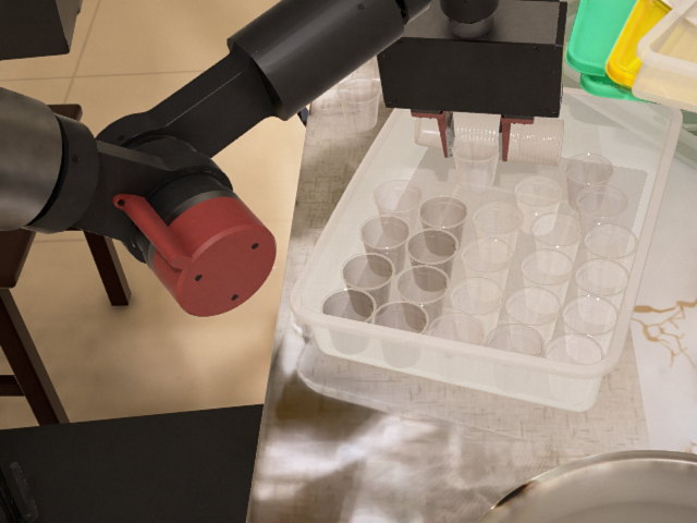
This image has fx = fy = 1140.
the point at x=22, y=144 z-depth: 20in
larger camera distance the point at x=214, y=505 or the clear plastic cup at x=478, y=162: The point at x=214, y=505
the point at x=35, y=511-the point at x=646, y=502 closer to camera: The point at x=646, y=502
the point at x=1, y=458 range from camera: 59in
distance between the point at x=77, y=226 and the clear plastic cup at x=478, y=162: 18in
